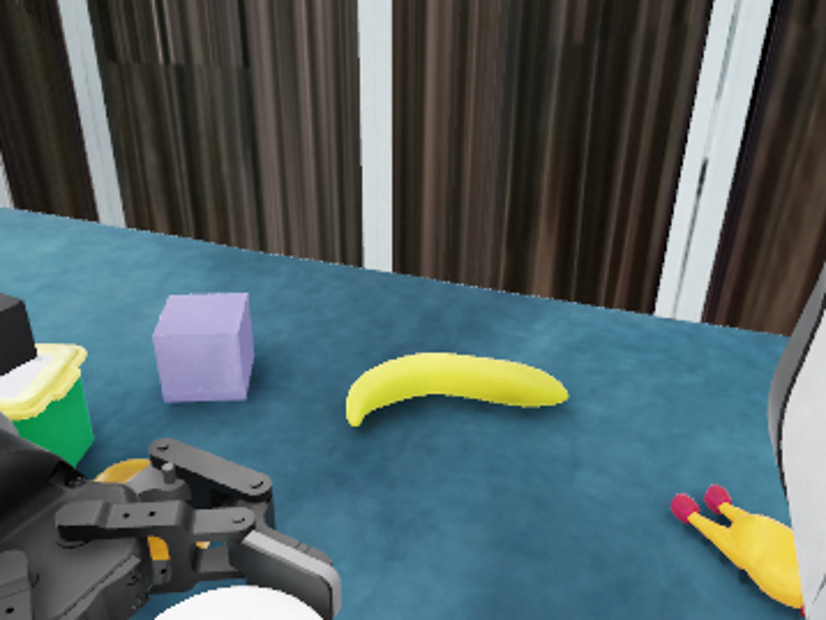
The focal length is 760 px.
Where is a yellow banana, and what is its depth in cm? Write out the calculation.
Position in the image: (414, 383)
Edges: (348, 393), (543, 373)
Span in the image = √((543 - 348)² + (393 - 373)²) = 196 px
Physical span ≈ 16.2 cm
Depth = focal length × physical span / span in the image = 760 × 16.2 / 196 = 62.8 cm
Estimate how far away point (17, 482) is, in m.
0.28
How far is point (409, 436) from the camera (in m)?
0.60
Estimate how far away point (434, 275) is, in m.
1.25
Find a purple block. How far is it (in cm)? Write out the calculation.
Position in the image: (208, 356)
Edges: (201, 295), (205, 400)
Span in the image = √((205 - 201)² + (400 - 295)²) = 105 px
Physical span ≈ 9.3 cm
Depth = focal length × physical span / span in the image = 760 × 9.3 / 105 = 67.3 cm
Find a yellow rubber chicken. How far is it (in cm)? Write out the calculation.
Position in the image: (748, 547)
Edges: (733, 564), (772, 518)
Span in the image = √((772 - 733)² + (564 - 518)²) = 60 px
Physical span ≈ 3.8 cm
Depth = focal length × physical span / span in the image = 760 × 3.8 / 60 = 48.1 cm
